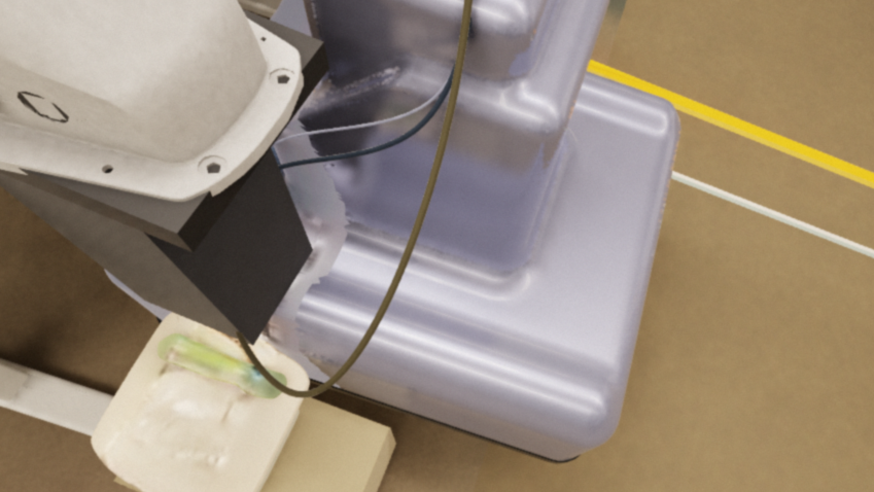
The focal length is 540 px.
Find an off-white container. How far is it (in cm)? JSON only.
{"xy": [166, 405], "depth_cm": 66.6}
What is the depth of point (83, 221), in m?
0.43
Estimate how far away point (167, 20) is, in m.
0.29
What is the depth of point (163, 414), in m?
0.66
